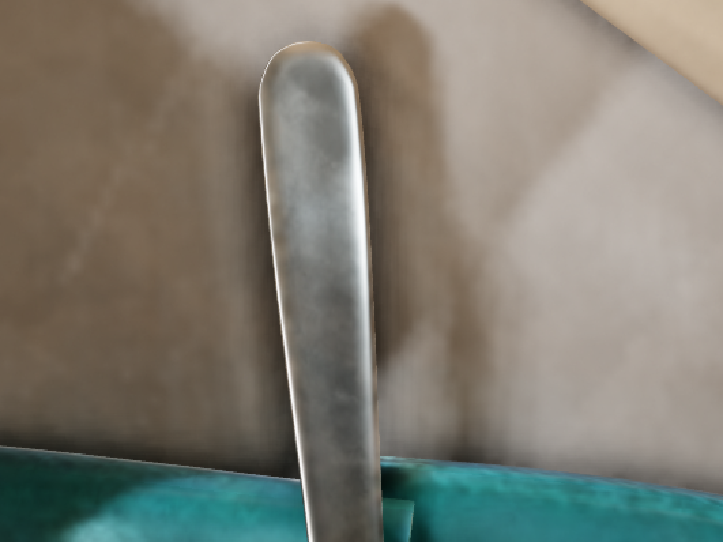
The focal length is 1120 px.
Please tell me the depth of the metal utensil at (326, 181) as seen from the camera. about 0.142 meters
Estimate the distance from the camera to the surface at (11, 347). about 0.165 meters
What depth would a depth sensor at the camera report for the surface at (485, 292)? about 0.154 meters
The surface at (134, 82) is how far from the camera? about 0.159 meters
